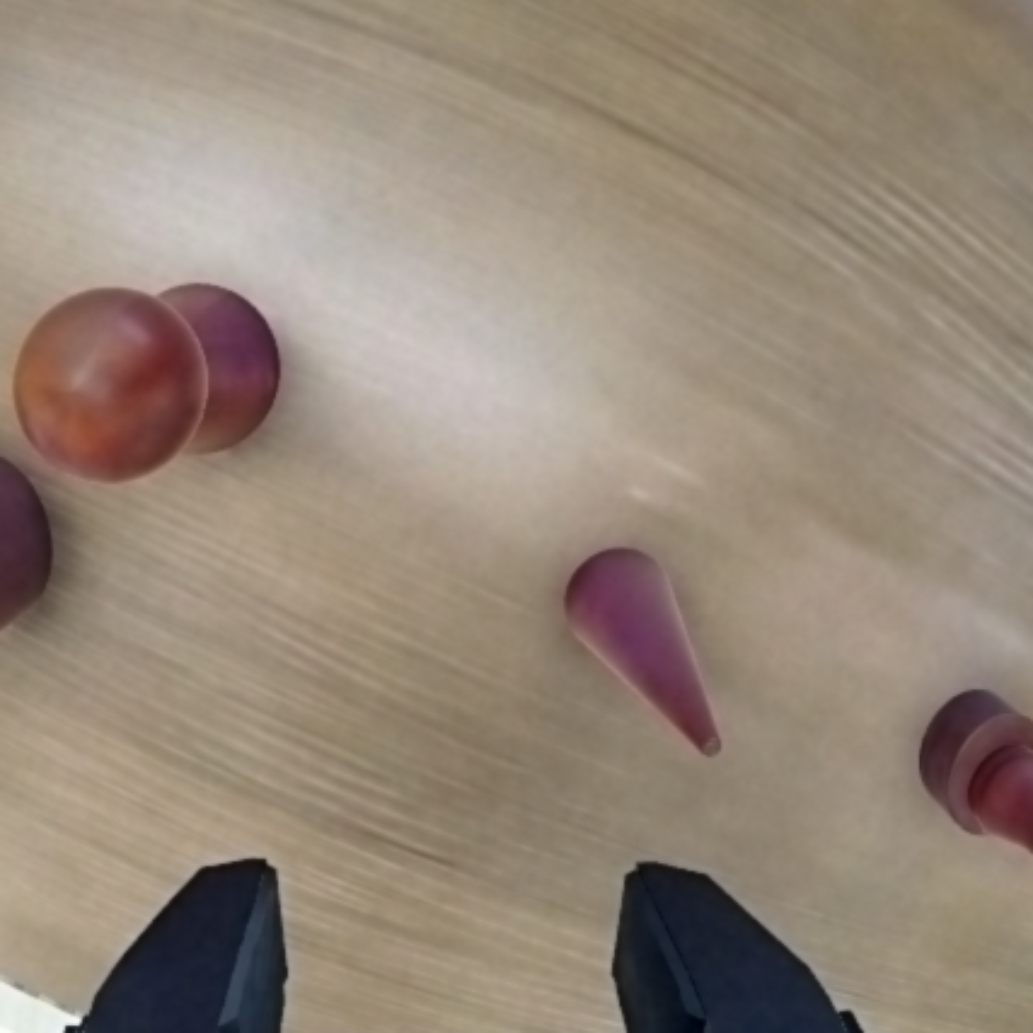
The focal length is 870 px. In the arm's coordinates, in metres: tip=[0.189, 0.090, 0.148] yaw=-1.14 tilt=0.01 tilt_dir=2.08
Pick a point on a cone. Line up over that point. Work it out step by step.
Cone: at (661, 664)
Spot straight below the gripper: (445, 688)
Offset right in the image ≈ 0.038 m
Offset up in the image ≈ 0.027 m
Image right, in the arm's axes = (cos(yaw), sin(yaw)) = (cos(-1.14), sin(-1.14)) = (0.418, -0.909)
Image up, in the arm's axes = (-sin(yaw), cos(yaw)) = (0.909, 0.418)
Move = offset right × image right + offset up × image up = 0.038 × (0.418, -0.909) + 0.027 × (0.909, 0.418) = (0.040, -0.023) m
Target = tip + move = (0.189, 0.090) + (0.040, -0.023) = (0.229, 0.067) m
Length of the move = √(0.040² + (-0.023)²) = 0.046 m
Lined up before moving (within 0.02 m)? 0.046 ≥ 0.02, so no
